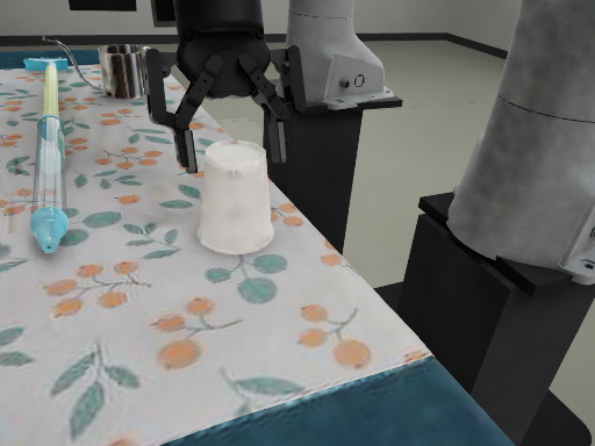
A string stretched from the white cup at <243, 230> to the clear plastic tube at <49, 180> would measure 21 centimeters.
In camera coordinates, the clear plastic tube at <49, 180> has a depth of 48 centimeters.
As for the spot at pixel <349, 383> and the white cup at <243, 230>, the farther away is the white cup at <243, 230>.
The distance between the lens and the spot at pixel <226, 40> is 41 centimeters.
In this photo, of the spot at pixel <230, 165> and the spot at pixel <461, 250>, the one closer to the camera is the spot at pixel <230, 165>.
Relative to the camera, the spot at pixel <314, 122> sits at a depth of 84 centimeters.
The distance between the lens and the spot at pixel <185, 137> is 41 centimeters.
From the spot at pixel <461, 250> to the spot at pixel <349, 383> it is 22 centimeters.
